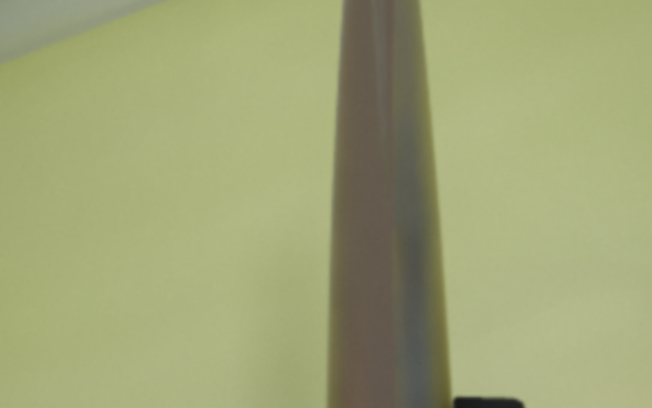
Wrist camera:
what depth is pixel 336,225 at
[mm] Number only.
139
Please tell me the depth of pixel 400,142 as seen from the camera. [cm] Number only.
14.1
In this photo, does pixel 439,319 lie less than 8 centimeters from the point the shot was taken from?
nope
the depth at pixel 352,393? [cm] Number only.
12.3
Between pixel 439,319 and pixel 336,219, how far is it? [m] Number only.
0.017
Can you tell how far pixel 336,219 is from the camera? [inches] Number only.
5.5
